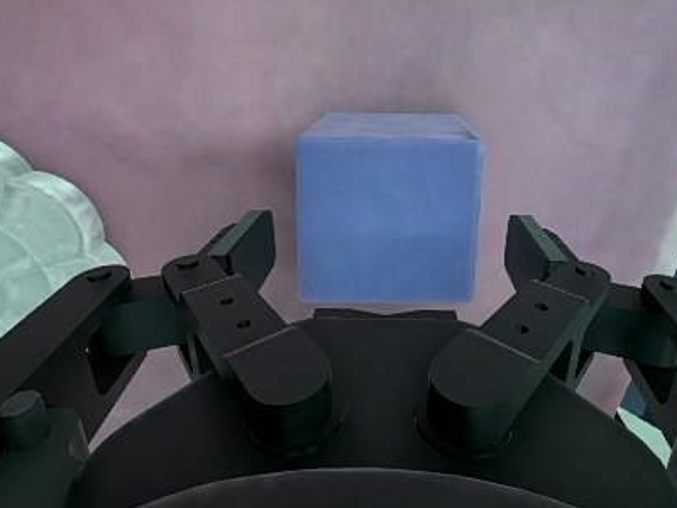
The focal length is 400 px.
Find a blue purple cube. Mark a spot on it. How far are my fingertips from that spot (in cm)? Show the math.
Where the fingertips would meet: at (390, 230), depth ≈ 15.4 cm
Blue purple cube: at (359, 204), depth ≈ 15.4 cm
Forward = object depth - fingertip depth = 15.4 - 15.4 = 0.0 cm
Right of the fingertips ≈ -1.2 cm
Down from the fingertips ≈ -1.0 cm
Distance = √(forward² + right² + down²) = √(0.0² + (-1.2)² + (-1.0)²) = 1.6 cm
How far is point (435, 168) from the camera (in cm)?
14.9
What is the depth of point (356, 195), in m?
0.15
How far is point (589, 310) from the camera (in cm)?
8.7
